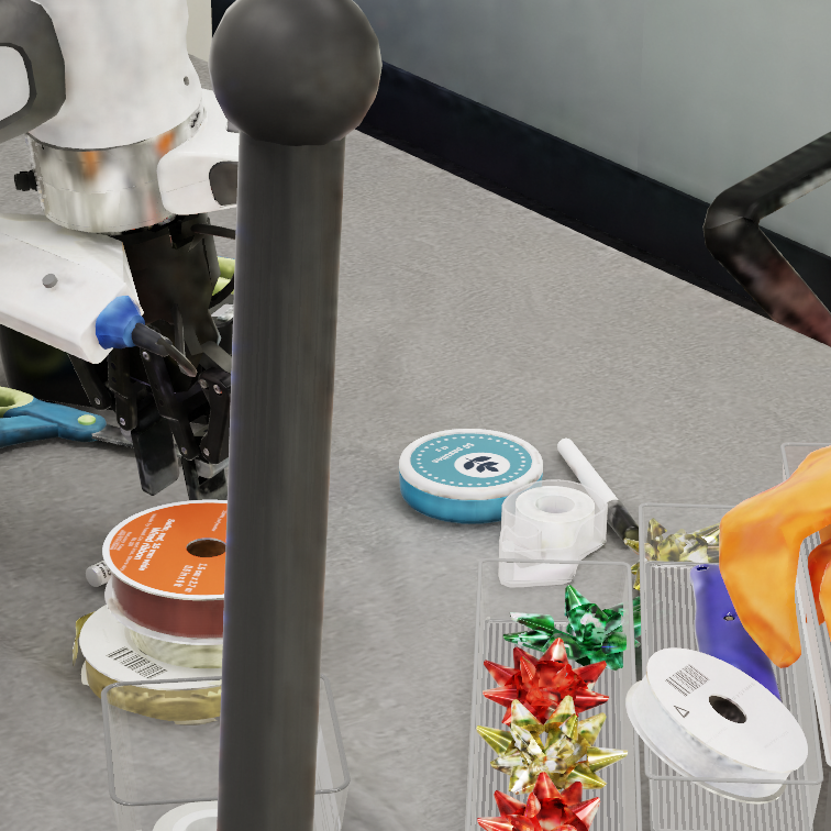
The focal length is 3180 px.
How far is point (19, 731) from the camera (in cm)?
151.4
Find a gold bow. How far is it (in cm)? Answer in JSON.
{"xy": [568, 746], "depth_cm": 146.2}
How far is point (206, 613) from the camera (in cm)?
150.1
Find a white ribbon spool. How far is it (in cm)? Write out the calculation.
Location: (679, 721)
Opposite edges: (644, 678), (789, 774)
Size in the image = √((789 − 644)² + (774 − 678)²) = 174 px
True size ≈ 7.6 cm
Distance from the camera = focal length × true size / size in the image = 3180 × 7.6 / 174 = 138.9 cm
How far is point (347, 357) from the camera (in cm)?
189.4
